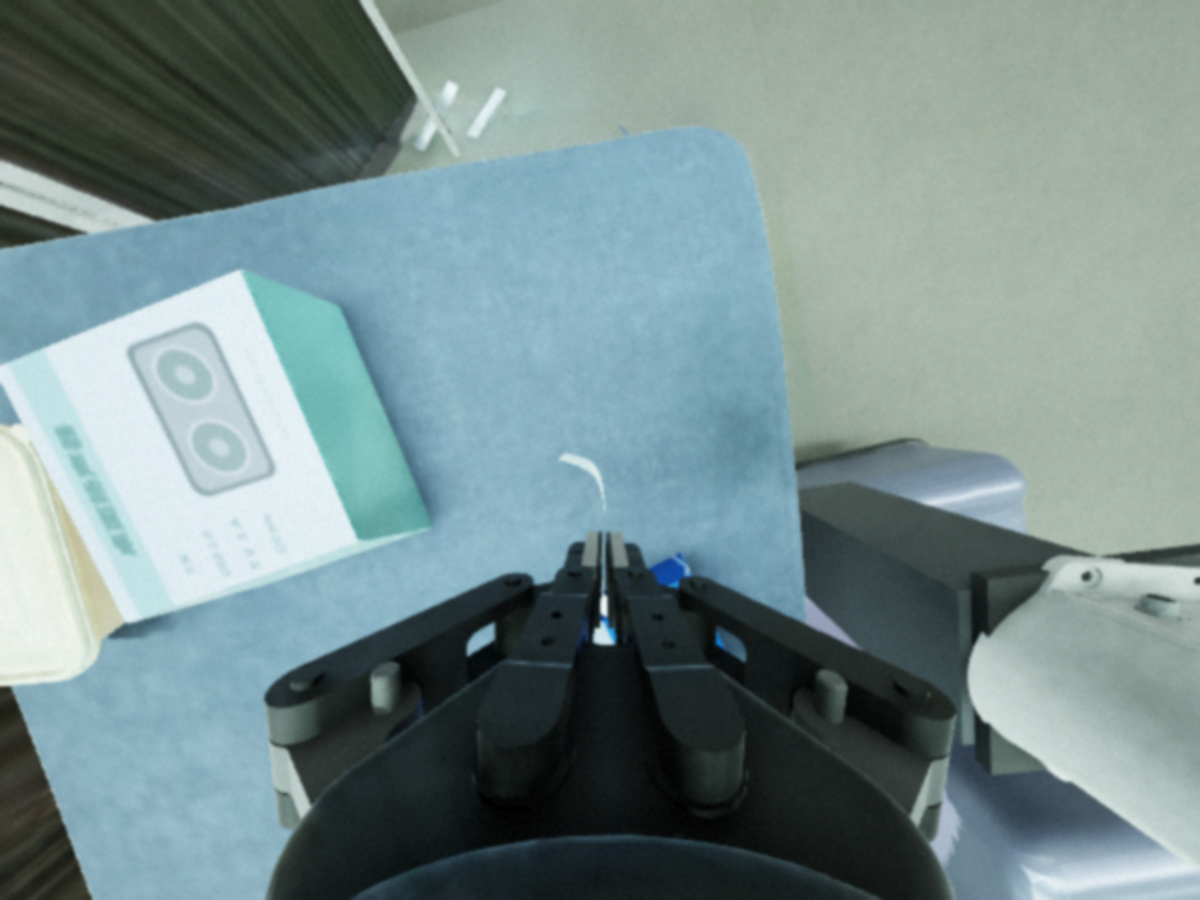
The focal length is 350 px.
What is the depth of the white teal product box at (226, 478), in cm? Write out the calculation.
True span ~ 17.3 cm
Edge pixels: (157, 304), (268, 582)
Apparent span = sqrt((268 - 157)**2 + (582 - 304)**2) = 299 px
Depth = focal length * true span / apparent span = 350 * 17.3 / 299 = 20.3 cm
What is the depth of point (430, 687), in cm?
7.8
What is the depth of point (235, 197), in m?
0.627
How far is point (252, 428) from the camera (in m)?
0.204
